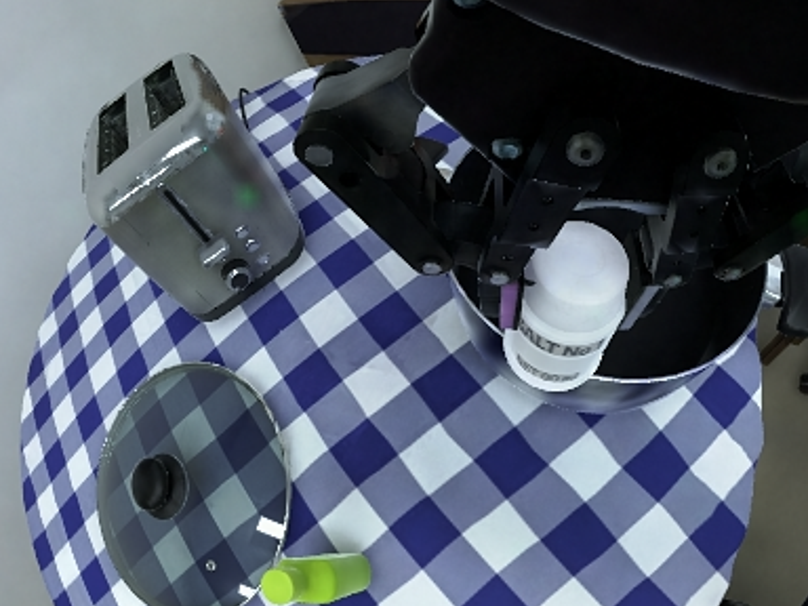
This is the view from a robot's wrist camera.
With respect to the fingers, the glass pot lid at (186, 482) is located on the left.
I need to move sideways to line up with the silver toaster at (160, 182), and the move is 26.8 centimetres left.
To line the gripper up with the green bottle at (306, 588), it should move 13.5 centimetres left and 12.5 centimetres down.
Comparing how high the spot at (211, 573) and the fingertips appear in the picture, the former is lower.
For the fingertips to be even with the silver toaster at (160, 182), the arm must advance 3.6 centimetres.
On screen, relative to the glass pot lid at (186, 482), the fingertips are higher.
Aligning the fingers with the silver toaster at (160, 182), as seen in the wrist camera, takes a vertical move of 13.7 centimetres up.
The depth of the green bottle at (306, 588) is 22.7 centimetres.
